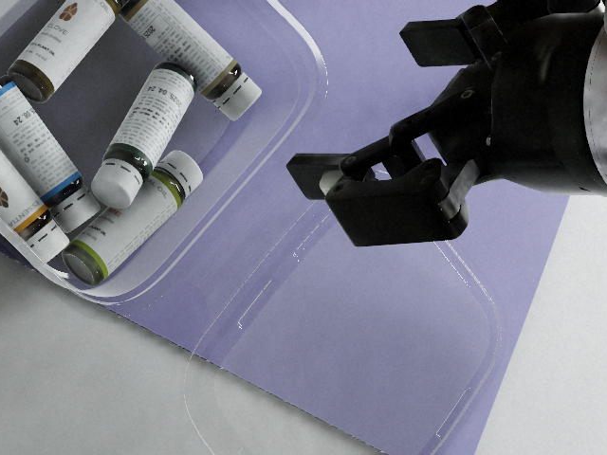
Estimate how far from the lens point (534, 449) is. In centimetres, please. Close to 120 cm.
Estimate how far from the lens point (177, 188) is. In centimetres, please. Close to 112 cm.
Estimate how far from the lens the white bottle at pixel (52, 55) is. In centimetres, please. Close to 110 cm.
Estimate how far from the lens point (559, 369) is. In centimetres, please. Close to 121 cm.
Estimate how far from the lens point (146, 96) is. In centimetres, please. Close to 112 cm.
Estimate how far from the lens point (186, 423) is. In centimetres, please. Close to 113 cm.
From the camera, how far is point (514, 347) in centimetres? 120 cm from the camera.
